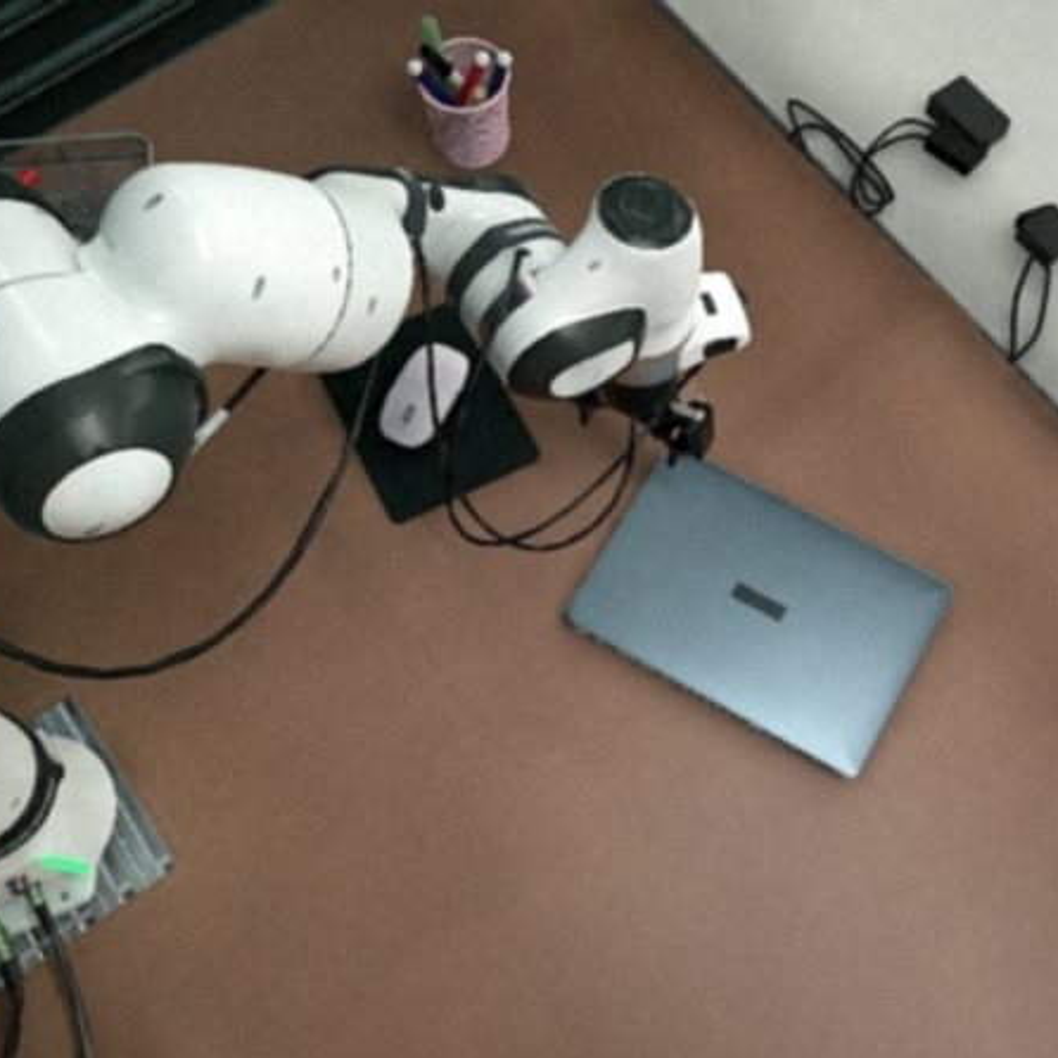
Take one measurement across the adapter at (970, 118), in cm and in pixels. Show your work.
Real size ≈ 8.7 cm
Endpoints: (939, 87), (996, 144)
Apparent size = sqrt((996 - 939)^2 + (144 - 87)^2) = 81 px
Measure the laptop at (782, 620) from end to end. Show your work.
Real size ≈ 30.3 cm
Endpoints: (614, 531), (905, 685)
Apparent size = sqrt((905 - 614)^2 + (685 - 531)^2) = 329 px
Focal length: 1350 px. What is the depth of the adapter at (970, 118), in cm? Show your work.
Distance from the camera = focal length * real size / apparent size = 1350 * 8.7 / 81 = 145.0 cm
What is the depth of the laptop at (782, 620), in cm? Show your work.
Distance from the camera = focal length * real size / apparent size = 1350 * 30.3 / 329 = 124.3 cm
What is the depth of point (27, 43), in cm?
192.4
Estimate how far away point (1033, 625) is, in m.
1.254
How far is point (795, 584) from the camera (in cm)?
125.6
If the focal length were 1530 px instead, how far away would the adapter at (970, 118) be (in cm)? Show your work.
Distance from the camera = focal length * real size / apparent size = 1530 * 8.7 / 81 = 164.3 cm
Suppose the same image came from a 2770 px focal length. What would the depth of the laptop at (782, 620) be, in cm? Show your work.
Distance from the camera = focal length * real size / apparent size = 2770 * 30.3 / 329 = 255.1 cm
